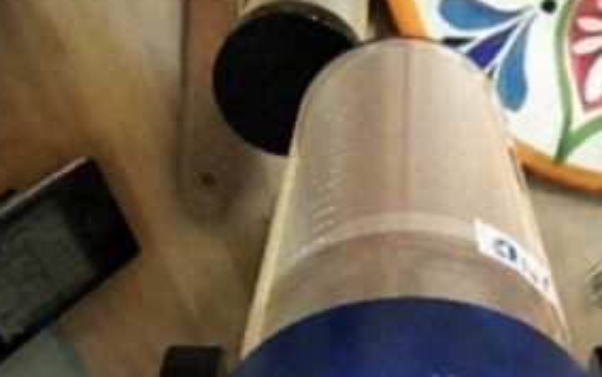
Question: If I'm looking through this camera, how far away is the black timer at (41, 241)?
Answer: ~38.3 cm

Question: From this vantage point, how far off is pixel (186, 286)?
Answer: ~44.2 cm

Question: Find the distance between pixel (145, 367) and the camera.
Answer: ~47.5 cm

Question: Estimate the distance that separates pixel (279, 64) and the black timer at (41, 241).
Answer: ~17.6 cm

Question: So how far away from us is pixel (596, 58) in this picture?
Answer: ~34.9 cm

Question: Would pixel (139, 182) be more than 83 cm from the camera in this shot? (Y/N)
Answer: N

